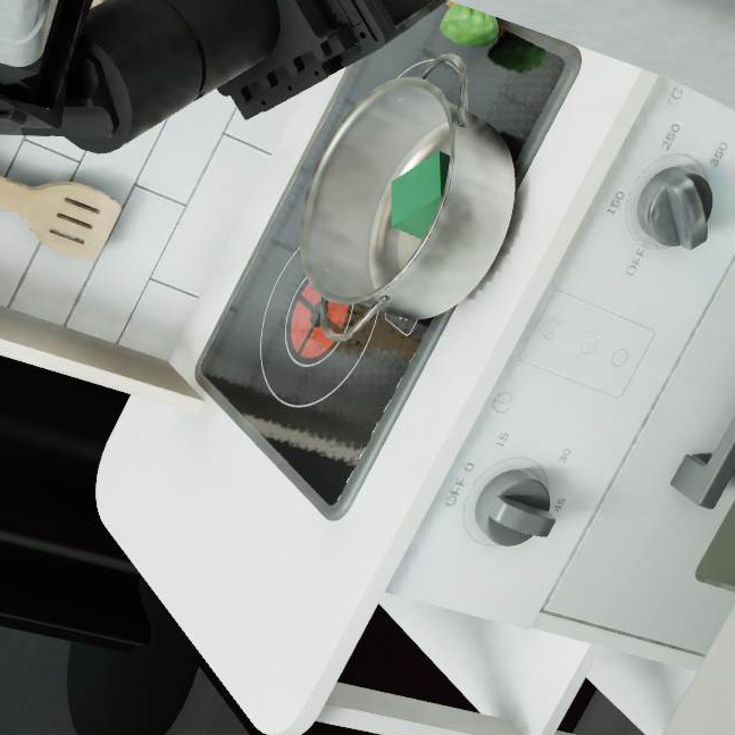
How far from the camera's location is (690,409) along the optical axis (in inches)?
40.20

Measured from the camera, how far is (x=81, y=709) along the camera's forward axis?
2169 mm

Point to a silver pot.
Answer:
[467, 226]

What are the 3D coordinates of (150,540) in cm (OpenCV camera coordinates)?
(-12.9, 10.3, 112.0)

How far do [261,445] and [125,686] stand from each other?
1125 millimetres

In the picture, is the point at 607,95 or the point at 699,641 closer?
the point at 607,95

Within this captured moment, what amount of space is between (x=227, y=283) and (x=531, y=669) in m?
0.29

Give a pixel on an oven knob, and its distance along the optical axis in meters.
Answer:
[682, 198], 0.924 meters

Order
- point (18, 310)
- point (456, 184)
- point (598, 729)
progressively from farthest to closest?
point (598, 729) > point (18, 310) > point (456, 184)

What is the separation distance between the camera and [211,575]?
1.06 meters

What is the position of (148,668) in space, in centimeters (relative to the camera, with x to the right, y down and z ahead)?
(-24.3, 33.3, 208.5)

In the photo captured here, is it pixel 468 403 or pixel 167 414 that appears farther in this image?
pixel 167 414

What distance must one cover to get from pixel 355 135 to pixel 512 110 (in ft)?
0.28

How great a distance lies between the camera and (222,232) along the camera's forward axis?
1.14 m

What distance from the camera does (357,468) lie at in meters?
0.98

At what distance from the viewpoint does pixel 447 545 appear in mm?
977

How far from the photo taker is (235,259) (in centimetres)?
113.5

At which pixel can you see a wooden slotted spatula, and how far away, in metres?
[43, 198], 1.052 metres

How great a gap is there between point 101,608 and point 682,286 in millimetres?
1229

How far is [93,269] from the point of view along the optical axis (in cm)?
111.2
